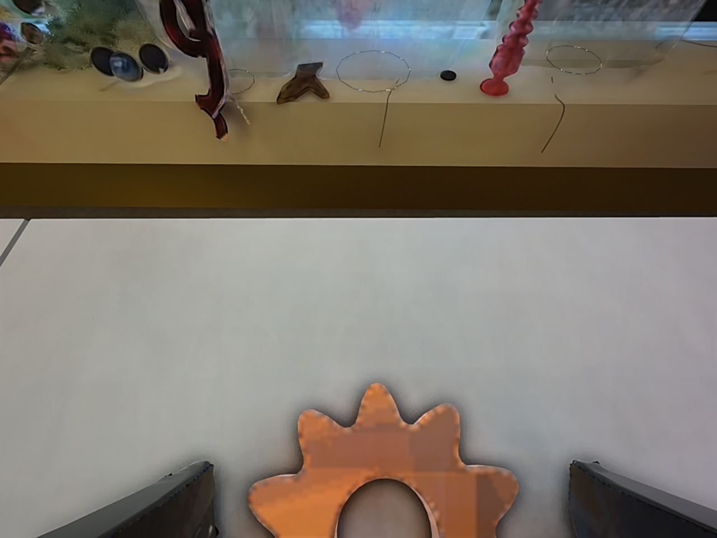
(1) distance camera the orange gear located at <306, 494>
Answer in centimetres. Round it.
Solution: about 6 centimetres
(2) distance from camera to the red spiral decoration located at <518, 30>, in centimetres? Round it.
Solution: about 67 centimetres
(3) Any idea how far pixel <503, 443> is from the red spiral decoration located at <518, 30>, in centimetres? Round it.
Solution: about 85 centimetres
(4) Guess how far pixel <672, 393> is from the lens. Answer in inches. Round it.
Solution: about 3 inches
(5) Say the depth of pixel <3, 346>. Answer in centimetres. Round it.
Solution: about 9 centimetres
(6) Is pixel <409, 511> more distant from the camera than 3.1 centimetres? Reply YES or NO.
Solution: YES
